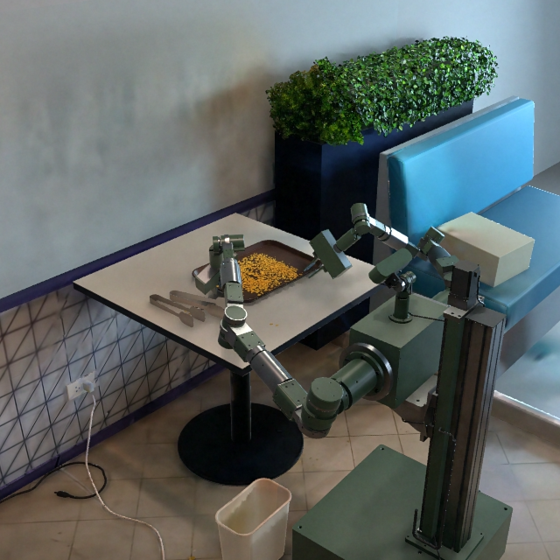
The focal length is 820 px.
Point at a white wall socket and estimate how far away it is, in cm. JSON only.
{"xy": [88, 382], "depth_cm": 305.3}
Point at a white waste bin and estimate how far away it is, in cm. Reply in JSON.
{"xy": [258, 504], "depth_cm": 274.1}
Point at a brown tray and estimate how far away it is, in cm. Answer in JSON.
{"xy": [301, 259], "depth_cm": 302.3}
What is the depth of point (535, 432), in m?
3.343
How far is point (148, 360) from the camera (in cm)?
329.9
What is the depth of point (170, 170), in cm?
306.4
